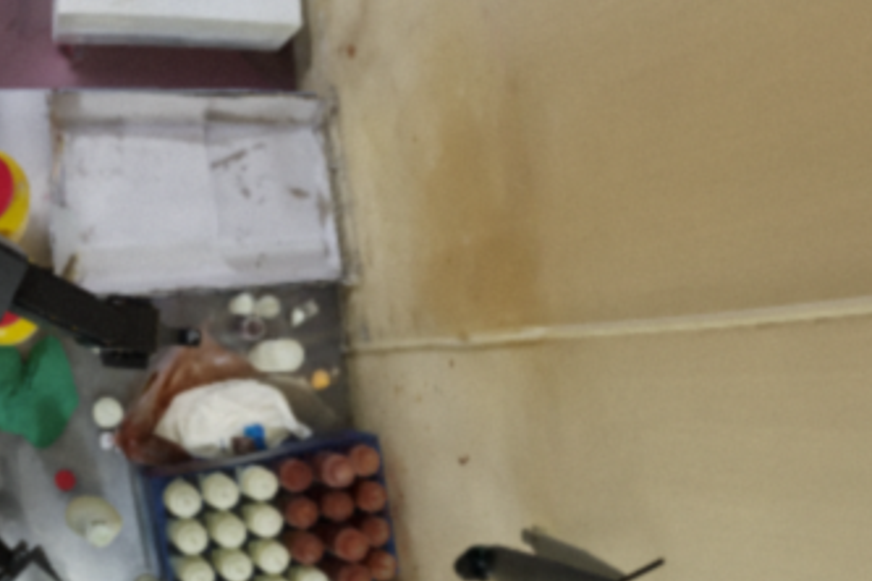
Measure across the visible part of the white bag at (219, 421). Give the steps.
Physical size ≈ 24.5 cm
Edges: (160, 435), (287, 405)
Size in the image = √((287 - 160)² + (435 - 405)²) = 130 px
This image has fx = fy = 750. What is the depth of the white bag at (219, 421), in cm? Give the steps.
Depth = focal length × physical size / size in the image = 750 × 24.5 / 130 = 141.3 cm
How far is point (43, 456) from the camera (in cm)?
121.2
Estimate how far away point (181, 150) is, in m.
1.396
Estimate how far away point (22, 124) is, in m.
1.269
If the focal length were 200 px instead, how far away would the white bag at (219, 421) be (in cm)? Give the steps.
Depth = focal length × physical size / size in the image = 200 × 24.5 / 130 = 37.7 cm
